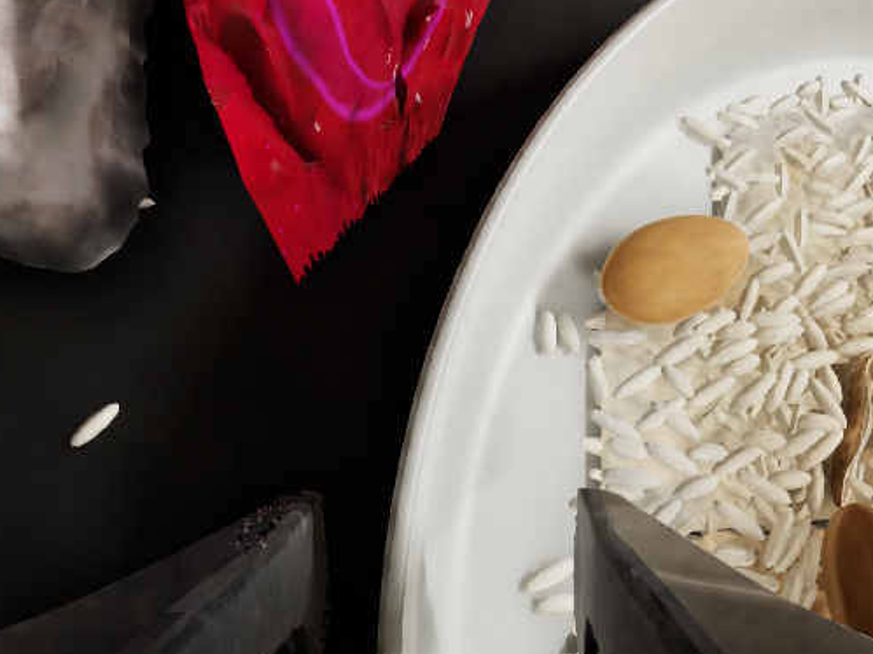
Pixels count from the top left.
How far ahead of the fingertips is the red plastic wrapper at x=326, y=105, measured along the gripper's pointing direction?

6 millimetres

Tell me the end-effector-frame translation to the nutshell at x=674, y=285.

26 millimetres right / 20 millimetres up / 25 millimetres forward

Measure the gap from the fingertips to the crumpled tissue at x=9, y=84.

61 millimetres

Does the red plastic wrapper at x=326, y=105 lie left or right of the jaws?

left

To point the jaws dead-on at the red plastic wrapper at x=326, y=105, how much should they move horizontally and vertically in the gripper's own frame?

10 millimetres left / 43 millimetres up

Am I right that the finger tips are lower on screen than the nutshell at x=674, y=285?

yes

